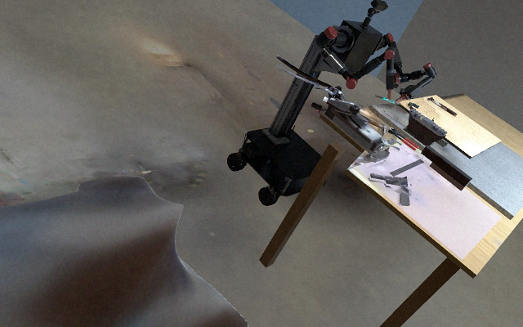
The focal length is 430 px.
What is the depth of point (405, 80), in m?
3.025
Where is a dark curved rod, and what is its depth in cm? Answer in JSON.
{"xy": [298, 71], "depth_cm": 254.1}
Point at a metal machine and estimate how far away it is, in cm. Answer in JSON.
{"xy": [346, 117], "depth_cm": 233.7}
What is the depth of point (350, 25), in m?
2.732
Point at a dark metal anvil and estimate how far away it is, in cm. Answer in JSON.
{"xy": [421, 125], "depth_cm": 266.2}
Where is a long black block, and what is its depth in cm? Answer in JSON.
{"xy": [458, 176], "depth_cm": 238.0}
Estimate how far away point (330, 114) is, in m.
2.437
